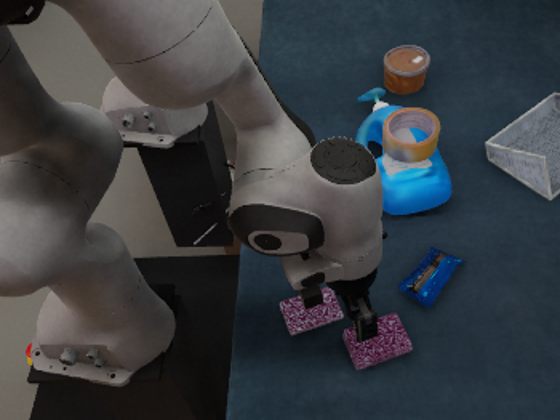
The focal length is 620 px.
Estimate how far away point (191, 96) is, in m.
0.535
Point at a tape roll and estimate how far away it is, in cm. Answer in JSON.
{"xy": [426, 117], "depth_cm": 109.1}
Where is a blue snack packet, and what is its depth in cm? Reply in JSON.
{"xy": [416, 284], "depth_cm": 100.2}
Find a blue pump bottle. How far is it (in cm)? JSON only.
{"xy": [407, 197], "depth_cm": 105.4}
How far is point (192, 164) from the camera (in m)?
1.290
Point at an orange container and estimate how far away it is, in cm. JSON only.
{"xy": [407, 84], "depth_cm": 125.9}
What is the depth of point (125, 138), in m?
1.223
